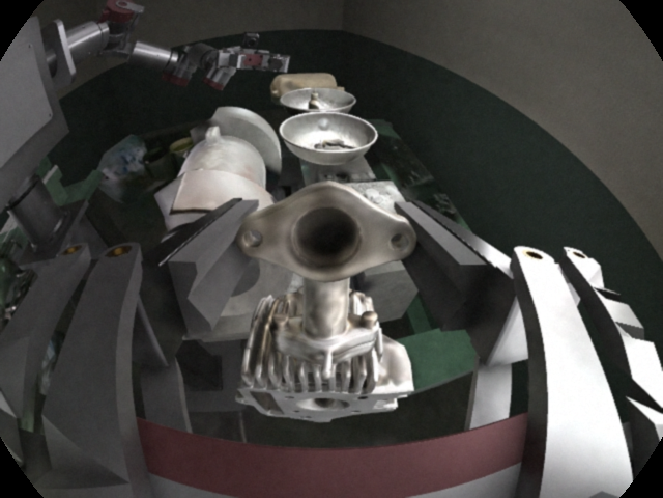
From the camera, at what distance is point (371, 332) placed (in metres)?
0.144

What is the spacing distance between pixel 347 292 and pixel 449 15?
165.8cm

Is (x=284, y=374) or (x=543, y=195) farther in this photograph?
(x=543, y=195)

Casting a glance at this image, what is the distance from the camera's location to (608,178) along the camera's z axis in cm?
46.5

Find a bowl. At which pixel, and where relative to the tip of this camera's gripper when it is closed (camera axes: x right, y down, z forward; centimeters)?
(307, 134), offset (-8.5, -39.8, 76.4)

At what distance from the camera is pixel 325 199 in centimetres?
8.2

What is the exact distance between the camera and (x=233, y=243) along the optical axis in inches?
3.48

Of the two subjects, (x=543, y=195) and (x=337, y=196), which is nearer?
(x=337, y=196)

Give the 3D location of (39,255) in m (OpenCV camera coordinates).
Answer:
(-0.577, 0.013, 0.285)

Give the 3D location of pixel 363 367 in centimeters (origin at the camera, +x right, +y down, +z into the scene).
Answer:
(1.9, 7.0, 14.3)

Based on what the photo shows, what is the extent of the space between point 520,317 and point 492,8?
4.669 ft

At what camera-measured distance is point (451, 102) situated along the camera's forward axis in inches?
46.83

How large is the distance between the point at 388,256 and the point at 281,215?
0.131ft

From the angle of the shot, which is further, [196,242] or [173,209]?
[173,209]

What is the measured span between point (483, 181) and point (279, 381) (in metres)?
1.289

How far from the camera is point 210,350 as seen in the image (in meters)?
1.255

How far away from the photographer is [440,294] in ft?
0.219

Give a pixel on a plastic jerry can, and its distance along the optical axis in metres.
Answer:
[281, 82], 1.043 metres

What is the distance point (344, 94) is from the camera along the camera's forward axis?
1042 mm
